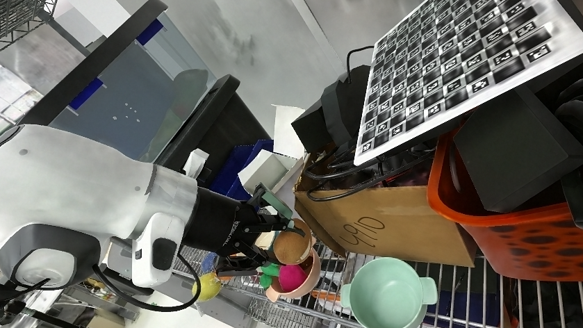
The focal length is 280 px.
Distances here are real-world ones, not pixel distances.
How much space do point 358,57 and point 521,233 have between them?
3.923 ft

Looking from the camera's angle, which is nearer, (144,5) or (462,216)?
(462,216)

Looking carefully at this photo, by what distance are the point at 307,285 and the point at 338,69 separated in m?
1.142

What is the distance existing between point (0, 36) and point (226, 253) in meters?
1.086

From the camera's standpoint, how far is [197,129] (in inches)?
33.74

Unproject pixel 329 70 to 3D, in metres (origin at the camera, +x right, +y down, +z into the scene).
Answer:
(0.188, -0.467, 1.444)

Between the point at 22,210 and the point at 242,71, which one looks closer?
the point at 22,210

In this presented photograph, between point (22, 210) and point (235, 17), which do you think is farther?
point (235, 17)

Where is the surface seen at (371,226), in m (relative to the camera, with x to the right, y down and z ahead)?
(0.128, 0.100, 0.450)

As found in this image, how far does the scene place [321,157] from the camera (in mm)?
512

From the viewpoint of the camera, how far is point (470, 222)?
0.271 metres

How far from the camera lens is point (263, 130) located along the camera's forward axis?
1.105 m

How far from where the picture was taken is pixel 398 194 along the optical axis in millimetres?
365

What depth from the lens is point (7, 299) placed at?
258 mm

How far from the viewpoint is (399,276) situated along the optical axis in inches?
18.84

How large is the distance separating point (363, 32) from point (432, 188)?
3.628ft

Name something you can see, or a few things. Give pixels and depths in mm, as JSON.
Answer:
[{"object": "black case", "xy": [529, 160], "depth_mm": 227}, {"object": "mint green pot", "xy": [395, 298], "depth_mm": 468}, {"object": "checkerboard calibration board", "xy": [475, 28], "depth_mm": 294}]

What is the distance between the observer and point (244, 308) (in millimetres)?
1402
